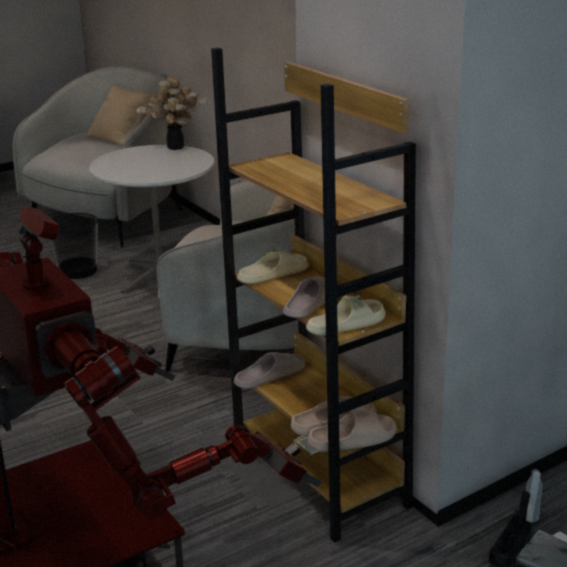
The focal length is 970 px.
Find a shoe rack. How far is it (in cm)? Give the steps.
Location: (389, 476)
Edges: (311, 69), (340, 539)
Span in pixels = √((340 - 311)² + (539 - 69)²) = 471 px
Real span ≈ 144.1 cm
Depth = focal length · real span / span in pixels = 970 · 144.1 / 471 = 296.8 cm
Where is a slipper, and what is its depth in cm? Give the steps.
Location: (367, 309)
Edges: (356, 296), (362, 327)
Span in pixels = √((362 - 356)² + (327 - 296)²) = 32 px
Real span ≈ 9.3 cm
Depth = focal length · real span / span in pixels = 970 · 9.3 / 32 = 281.9 cm
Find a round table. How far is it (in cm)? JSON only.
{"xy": [161, 181], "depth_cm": 428.4}
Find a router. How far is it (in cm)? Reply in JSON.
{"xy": [555, 558], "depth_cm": 286.4}
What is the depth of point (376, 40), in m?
2.753
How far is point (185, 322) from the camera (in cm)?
378.6
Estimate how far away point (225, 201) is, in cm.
306.3
